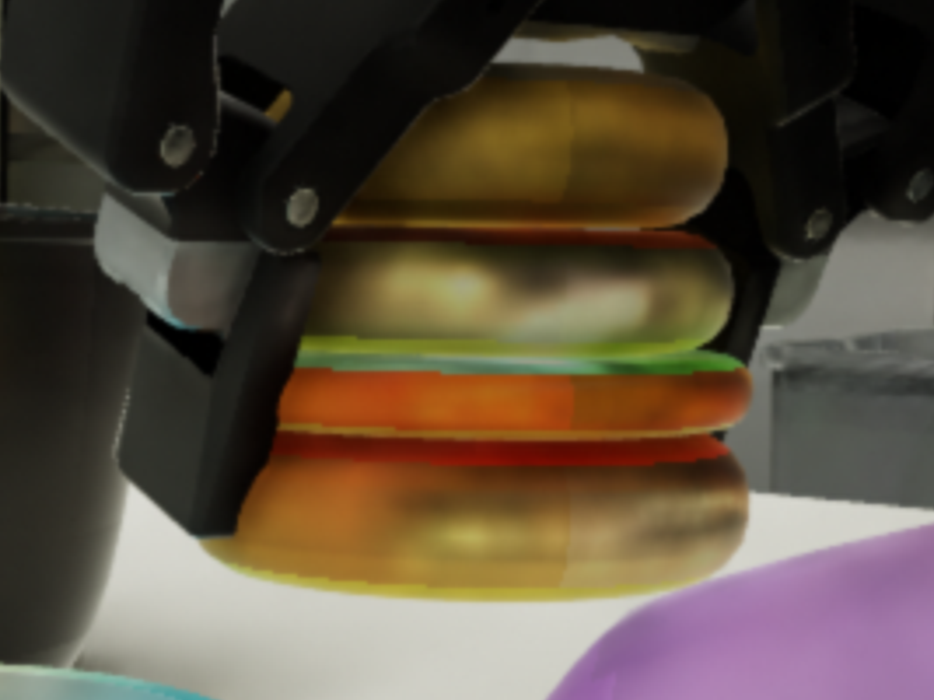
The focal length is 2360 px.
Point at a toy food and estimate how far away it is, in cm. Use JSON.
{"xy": [463, 302], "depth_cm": 26.8}
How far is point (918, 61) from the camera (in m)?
0.324
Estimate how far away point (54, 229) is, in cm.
36.8
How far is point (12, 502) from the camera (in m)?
0.372
